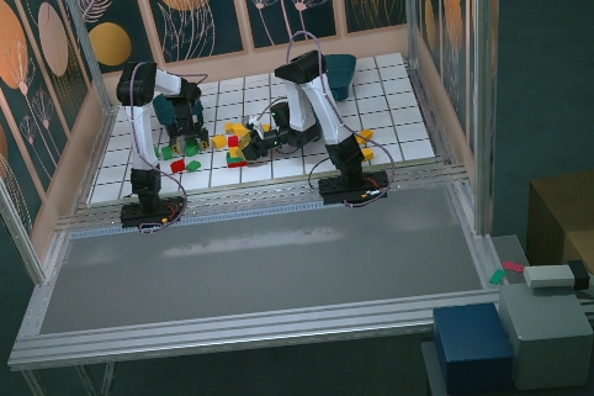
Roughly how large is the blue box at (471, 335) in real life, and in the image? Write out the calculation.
Actual size ≈ 18.6 cm
Edges: (468, 304), (477, 393)
Apparent size = √((477 − 468)² + (393 − 304)²) = 89 px
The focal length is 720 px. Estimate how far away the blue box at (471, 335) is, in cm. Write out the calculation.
Depth = focal length × actual size ÷ apparent size = 720 × 18.6 ÷ 89 = 150.5 cm
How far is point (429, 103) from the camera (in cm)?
247.2
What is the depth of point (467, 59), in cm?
184.5
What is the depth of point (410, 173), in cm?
211.3
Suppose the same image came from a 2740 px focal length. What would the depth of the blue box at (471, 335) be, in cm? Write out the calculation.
Depth = focal length × actual size ÷ apparent size = 2740 × 18.6 ÷ 89 = 572.6 cm
